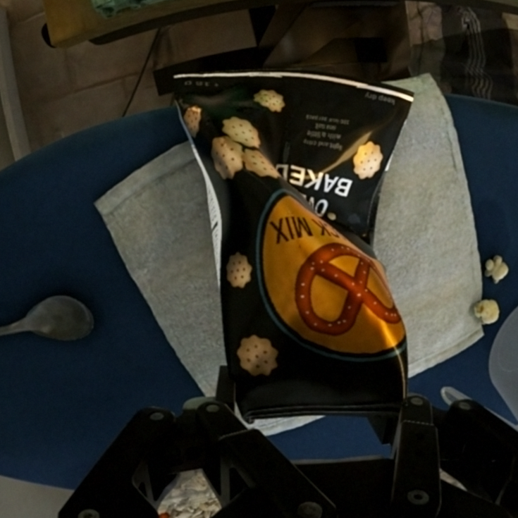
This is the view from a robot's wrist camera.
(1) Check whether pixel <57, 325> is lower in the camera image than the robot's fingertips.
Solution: No.
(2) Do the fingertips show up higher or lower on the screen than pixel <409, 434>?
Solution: In the picture, the fingertips appear higher than pixel <409, 434>.
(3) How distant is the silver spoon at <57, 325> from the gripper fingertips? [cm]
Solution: The distance separating the silver spoon at <57, 325> from the fingertips is 17.2cm.
